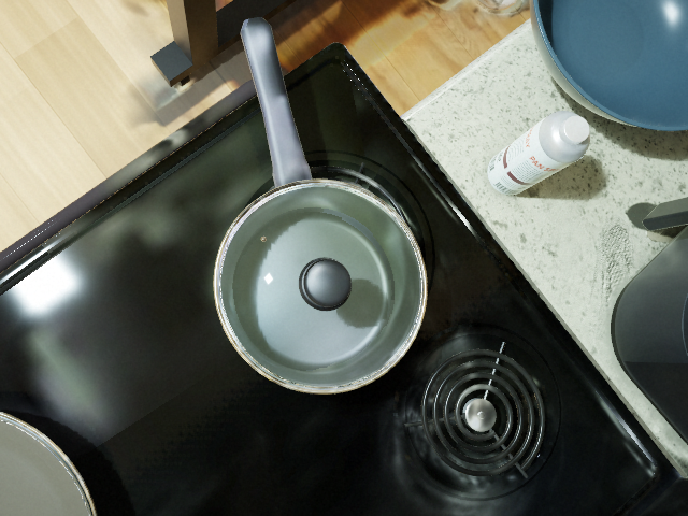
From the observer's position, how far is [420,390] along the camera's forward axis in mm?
800

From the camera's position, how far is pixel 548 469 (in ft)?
2.626

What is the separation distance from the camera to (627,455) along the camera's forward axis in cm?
81.4

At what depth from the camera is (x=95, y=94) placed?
68.11 inches

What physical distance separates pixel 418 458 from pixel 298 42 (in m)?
1.286

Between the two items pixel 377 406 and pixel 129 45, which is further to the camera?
pixel 129 45

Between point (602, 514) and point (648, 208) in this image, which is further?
point (648, 208)

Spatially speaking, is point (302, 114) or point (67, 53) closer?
point (302, 114)

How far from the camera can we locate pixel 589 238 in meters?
0.891

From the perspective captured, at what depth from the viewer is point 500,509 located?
0.788m

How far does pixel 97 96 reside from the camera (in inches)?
68.12

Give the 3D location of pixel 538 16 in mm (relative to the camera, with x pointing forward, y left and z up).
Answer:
(768, -201, 250)

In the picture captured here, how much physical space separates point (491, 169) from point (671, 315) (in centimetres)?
25.1

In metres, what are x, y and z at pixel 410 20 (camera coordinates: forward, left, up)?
(1.863, -0.166, 0.595)

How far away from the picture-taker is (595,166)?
0.902 metres

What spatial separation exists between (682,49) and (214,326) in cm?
65.0

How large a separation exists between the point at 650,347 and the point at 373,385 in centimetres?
29.7

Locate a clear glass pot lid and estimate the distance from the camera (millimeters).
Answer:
(321, 267), 639 millimeters
